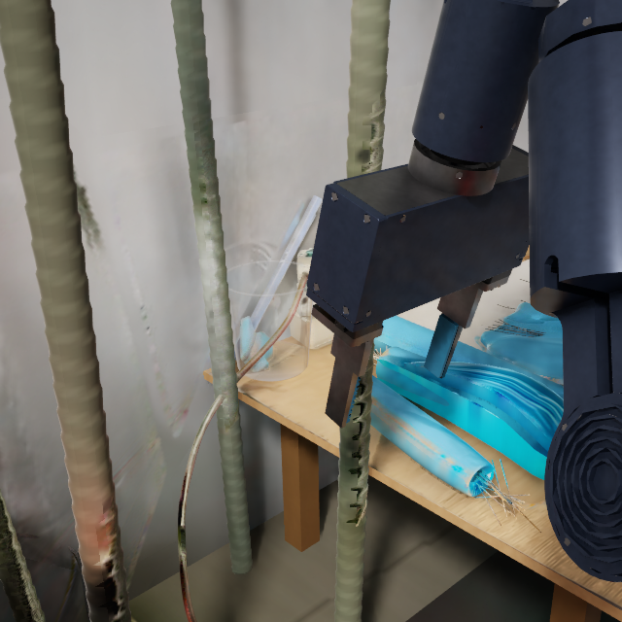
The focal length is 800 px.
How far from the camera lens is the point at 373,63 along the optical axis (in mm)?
516

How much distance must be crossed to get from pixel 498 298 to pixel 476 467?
1.362 ft

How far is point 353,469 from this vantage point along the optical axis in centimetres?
65.6

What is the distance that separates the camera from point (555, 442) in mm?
340

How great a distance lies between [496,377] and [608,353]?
379 mm

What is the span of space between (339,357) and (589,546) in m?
0.22

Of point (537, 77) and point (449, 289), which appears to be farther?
point (449, 289)

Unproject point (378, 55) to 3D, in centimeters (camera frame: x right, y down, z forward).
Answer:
(4.4, -16.5, 51.5)

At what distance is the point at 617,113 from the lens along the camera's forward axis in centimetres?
31.9

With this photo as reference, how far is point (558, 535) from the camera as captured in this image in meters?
0.33

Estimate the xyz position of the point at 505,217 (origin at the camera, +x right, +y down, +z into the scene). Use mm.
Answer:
(120, -58, 491)

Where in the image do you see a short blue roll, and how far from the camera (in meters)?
[442,457], 0.643 meters

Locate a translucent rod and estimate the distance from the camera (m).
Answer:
(293,242), 0.863 m

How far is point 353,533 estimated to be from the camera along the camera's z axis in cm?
68.4

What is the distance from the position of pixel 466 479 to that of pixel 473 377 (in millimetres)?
119

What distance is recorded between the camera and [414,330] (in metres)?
0.83

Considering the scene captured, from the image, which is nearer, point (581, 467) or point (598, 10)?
point (581, 467)

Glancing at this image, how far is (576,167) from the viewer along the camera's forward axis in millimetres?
322

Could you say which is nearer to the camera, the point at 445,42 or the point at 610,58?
the point at 610,58
